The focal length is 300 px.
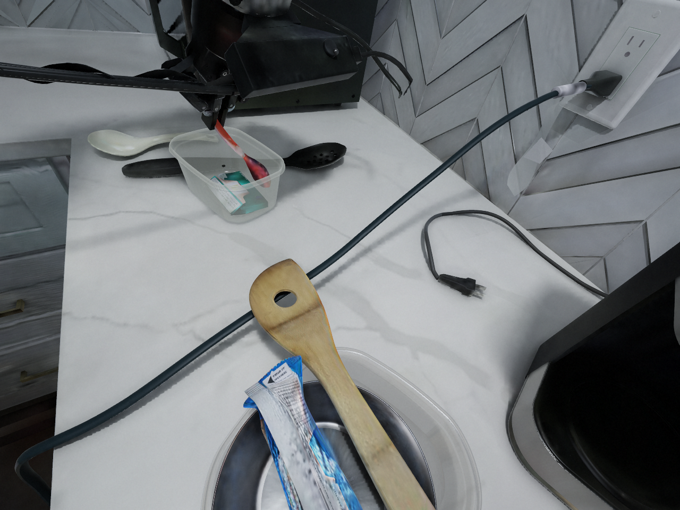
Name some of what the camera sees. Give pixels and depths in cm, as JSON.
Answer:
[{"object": "white utensil", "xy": [104, 137], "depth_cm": 49.3}, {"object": "black slotted spoon", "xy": [307, 155], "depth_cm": 56.5}, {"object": "light wooden spoon", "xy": [306, 332], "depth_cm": 24.6}, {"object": "red utensil", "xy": [258, 171], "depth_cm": 41.3}, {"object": "power cord", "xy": [32, 476], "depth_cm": 25.2}]

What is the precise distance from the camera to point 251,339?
1.018 ft

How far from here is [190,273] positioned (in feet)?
1.162

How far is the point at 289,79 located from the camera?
0.266 metres

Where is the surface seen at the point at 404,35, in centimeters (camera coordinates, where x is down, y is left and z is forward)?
(-47.1, -13.7, 65.1)

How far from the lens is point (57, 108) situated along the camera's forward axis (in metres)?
0.559

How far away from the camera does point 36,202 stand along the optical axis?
0.561 metres

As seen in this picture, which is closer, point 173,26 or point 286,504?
point 286,504

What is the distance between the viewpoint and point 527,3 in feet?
1.428

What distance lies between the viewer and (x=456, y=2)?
1.743 feet

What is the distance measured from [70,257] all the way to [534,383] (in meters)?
0.510

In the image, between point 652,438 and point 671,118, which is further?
point 671,118

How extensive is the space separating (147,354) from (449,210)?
0.473 m

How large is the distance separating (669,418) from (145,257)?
0.553 metres

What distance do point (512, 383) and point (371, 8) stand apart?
27.83 inches

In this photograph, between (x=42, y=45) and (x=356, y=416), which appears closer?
(x=356, y=416)

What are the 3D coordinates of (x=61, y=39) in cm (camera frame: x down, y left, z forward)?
(-56.5, 72.9, 79.5)

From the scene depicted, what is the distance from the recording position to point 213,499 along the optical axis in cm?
17.1
